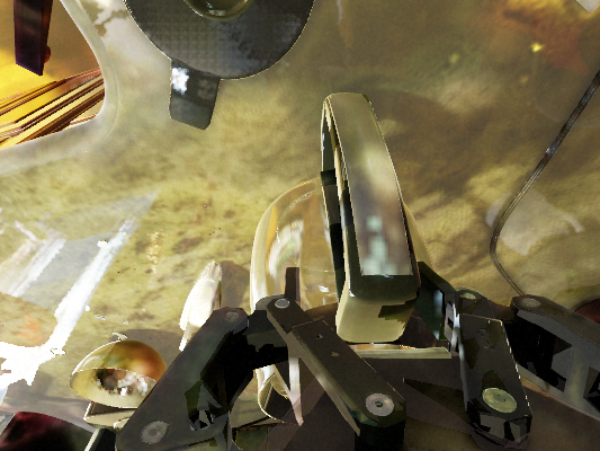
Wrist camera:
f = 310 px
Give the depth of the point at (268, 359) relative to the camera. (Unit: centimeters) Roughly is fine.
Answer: 11 centimeters
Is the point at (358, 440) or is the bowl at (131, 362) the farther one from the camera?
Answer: the bowl at (131, 362)
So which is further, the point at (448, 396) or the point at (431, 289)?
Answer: the point at (431, 289)
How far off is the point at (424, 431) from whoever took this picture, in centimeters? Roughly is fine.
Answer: 7 centimeters
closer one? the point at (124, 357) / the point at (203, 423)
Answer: the point at (203, 423)
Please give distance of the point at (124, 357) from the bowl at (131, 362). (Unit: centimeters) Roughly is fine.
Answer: 1 centimeter
